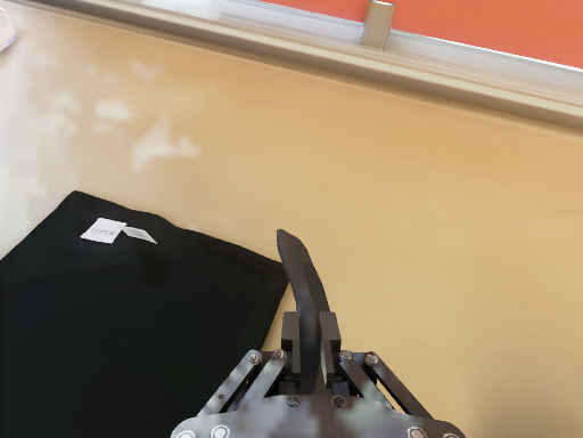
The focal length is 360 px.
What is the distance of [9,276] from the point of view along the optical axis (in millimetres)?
405

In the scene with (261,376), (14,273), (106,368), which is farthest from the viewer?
(14,273)

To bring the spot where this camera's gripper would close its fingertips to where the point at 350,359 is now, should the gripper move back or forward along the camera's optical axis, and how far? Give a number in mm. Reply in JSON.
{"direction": "back", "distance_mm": 33}

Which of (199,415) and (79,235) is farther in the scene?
(79,235)

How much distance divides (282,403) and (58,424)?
31.4 centimetres

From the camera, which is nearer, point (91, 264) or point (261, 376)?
point (261, 376)

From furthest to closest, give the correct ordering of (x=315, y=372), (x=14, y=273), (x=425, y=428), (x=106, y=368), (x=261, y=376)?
(x=14, y=273), (x=106, y=368), (x=315, y=372), (x=261, y=376), (x=425, y=428)

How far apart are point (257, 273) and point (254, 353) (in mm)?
269

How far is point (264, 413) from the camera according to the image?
0.118 meters

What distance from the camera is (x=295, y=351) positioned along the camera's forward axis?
0.150 metres

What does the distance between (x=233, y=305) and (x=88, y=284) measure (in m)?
0.164

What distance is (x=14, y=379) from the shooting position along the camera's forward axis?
34.6 cm

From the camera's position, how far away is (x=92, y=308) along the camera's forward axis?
15.25 inches

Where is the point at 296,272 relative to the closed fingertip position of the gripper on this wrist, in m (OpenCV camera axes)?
(-0.006, -0.021, 0.024)

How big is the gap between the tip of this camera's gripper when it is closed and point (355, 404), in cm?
6.0

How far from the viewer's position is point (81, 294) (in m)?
0.396

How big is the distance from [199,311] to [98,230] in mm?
167

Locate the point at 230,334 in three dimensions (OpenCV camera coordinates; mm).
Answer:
(-63, 119, 376)

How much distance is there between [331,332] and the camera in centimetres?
16.0

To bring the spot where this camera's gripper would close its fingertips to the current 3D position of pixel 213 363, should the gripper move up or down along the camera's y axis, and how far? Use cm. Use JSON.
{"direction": "down", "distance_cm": 9.1}

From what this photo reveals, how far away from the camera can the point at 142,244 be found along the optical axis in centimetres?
43.3

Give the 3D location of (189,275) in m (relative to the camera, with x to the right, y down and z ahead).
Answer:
(-0.115, 0.064, 0.413)

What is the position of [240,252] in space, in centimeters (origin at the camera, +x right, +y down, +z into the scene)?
(-6.0, 4.0, 43.3)

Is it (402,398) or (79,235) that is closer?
(402,398)

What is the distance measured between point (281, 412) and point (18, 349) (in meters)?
0.367

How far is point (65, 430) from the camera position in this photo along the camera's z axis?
323 millimetres

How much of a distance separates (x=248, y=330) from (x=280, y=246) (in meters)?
0.200
